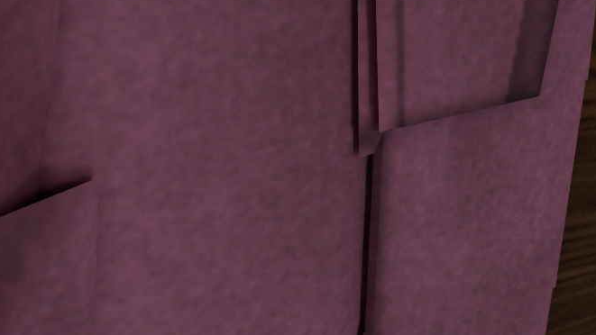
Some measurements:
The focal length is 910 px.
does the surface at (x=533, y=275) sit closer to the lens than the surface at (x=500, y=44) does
Nope.
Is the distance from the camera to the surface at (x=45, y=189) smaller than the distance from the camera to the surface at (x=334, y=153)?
Yep.
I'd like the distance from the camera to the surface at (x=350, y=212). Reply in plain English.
Depth: 23.5 cm.
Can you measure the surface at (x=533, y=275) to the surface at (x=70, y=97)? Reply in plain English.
16.9 cm
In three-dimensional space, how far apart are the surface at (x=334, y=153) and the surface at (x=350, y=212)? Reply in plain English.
I get 1.9 cm.
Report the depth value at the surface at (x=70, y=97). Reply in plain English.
Approximately 17.8 cm.
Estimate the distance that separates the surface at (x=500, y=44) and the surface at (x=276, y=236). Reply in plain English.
That's roughly 7.7 cm.
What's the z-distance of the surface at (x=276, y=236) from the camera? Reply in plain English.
22.2 cm, roughly.
